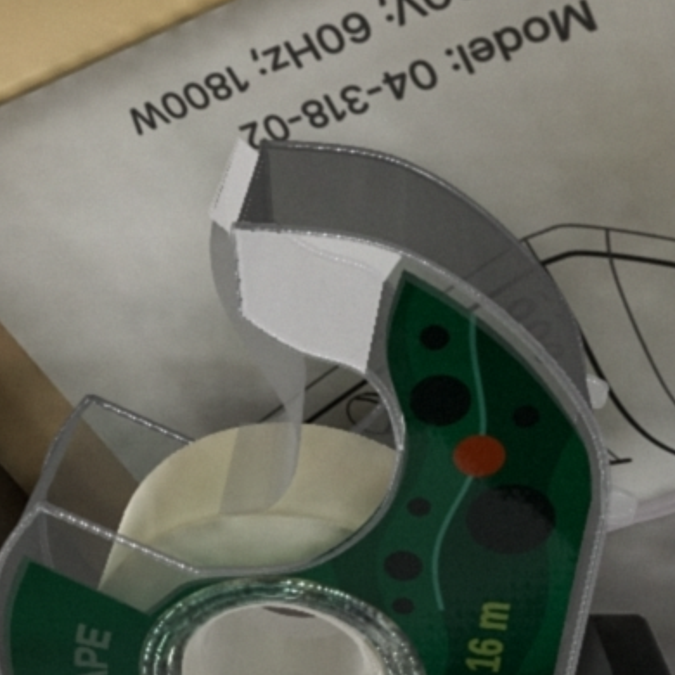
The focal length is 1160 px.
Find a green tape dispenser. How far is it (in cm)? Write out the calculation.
Location: (127, 618)
Edges: (85, 398), (581, 646)
Span in pixels = √((581 - 85)² + (646 - 398)²) = 555 px
True span ≈ 6.9 cm
Depth = focal length × true span / span in pixels = 1160 × 6.9 / 555 = 14.4 cm
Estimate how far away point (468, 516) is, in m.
0.126
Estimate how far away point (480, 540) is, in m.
0.128
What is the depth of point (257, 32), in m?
0.126
